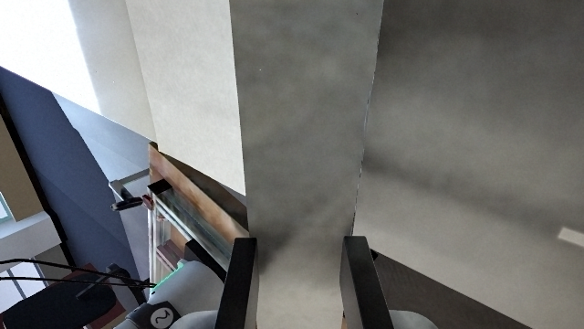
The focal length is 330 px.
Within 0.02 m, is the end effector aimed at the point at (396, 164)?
no
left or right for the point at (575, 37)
right
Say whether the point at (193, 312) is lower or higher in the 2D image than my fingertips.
lower
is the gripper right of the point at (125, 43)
yes
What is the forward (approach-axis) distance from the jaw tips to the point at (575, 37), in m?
0.05 m
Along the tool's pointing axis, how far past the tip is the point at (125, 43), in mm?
263 mm
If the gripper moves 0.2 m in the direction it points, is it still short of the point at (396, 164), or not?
no
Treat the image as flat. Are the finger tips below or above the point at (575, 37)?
below
